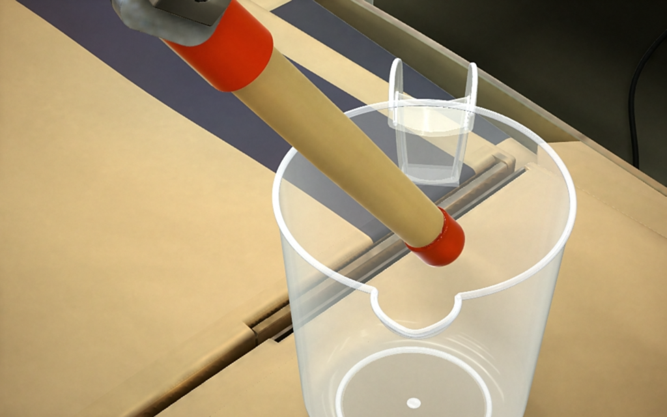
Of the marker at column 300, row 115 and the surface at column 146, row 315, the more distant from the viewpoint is the surface at column 146, row 315.
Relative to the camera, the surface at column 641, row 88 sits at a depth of 179.6 cm.
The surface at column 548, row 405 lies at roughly 53.4 cm from the camera.
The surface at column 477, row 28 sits 187.0 cm from the camera.
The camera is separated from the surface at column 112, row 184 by 61.7 cm.
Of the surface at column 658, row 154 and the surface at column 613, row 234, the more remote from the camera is the surface at column 658, row 154.
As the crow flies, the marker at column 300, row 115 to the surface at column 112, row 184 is 25.2 cm.
